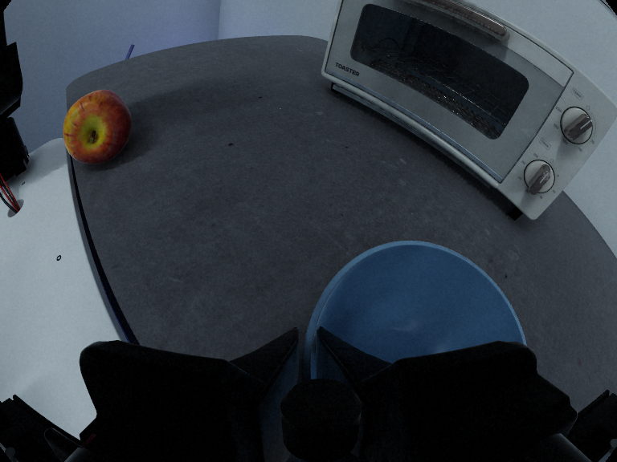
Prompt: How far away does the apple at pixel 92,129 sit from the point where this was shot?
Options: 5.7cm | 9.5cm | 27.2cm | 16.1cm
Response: 16.1cm

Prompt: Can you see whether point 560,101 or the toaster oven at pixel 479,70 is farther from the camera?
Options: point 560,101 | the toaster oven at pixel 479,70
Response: the toaster oven at pixel 479,70

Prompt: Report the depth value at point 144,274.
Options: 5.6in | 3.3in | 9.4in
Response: 5.6in

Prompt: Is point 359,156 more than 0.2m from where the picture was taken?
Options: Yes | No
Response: Yes

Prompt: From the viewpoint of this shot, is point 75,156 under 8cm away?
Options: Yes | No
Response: No

